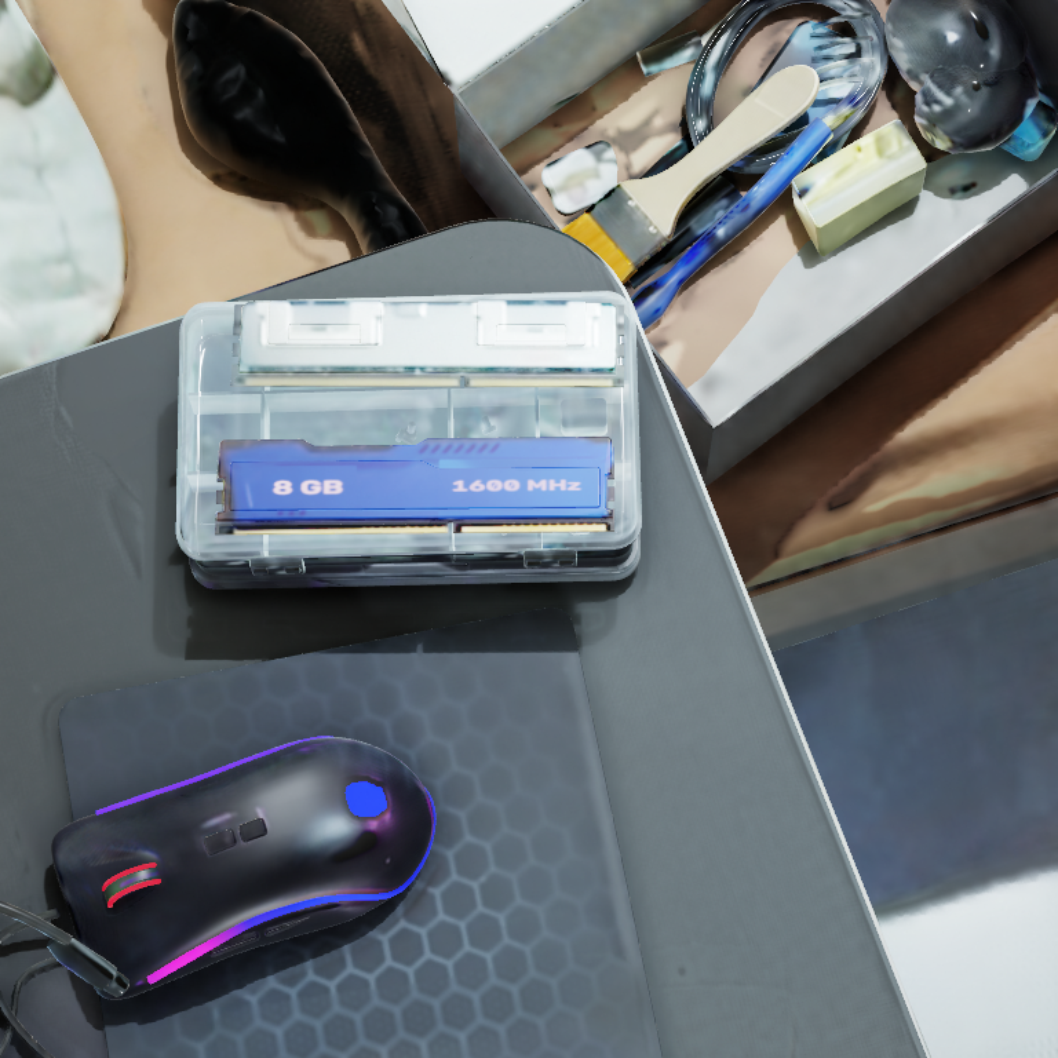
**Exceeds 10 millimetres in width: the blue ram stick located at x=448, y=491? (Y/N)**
Y

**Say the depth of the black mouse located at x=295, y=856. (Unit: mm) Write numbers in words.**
one thousand one hundred nine millimetres

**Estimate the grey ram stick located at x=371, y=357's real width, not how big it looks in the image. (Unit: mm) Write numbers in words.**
thirty millimetres

